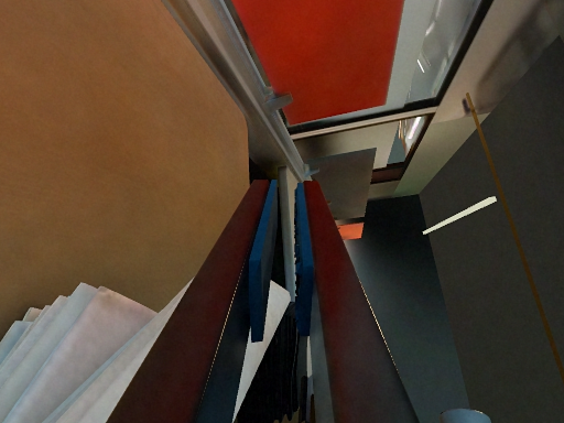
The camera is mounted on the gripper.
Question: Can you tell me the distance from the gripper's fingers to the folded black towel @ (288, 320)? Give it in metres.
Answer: 0.375

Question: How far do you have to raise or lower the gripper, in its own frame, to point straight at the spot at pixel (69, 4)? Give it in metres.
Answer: up by 0.122

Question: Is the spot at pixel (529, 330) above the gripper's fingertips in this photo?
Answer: no

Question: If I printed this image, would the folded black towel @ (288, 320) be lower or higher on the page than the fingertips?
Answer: lower

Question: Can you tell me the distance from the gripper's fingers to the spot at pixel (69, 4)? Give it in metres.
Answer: 0.301

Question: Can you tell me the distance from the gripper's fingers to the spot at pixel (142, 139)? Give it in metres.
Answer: 0.269

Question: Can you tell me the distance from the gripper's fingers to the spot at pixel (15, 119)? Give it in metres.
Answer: 0.218

